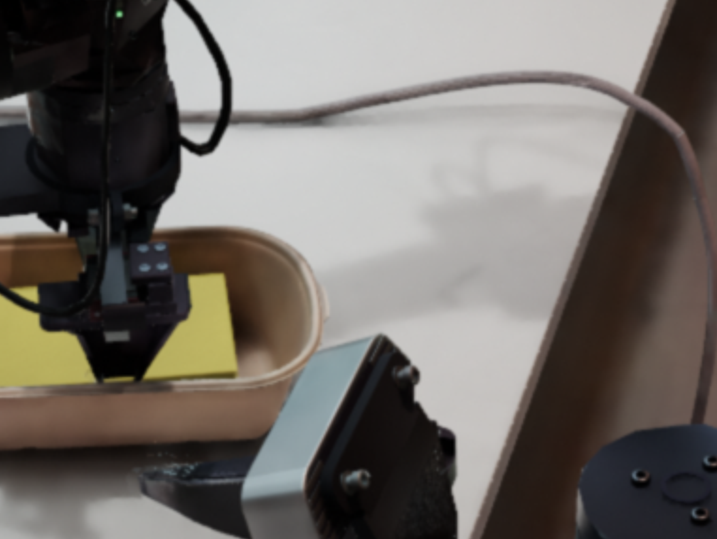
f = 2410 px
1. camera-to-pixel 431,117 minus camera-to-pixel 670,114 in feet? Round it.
Approximately -5 feet
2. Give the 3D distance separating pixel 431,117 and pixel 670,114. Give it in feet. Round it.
Approximately 5 feet
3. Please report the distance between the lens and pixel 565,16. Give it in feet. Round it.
Approximately 4 feet
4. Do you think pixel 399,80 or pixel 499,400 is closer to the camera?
Pixel 499,400
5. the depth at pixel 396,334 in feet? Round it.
Approximately 4 feet
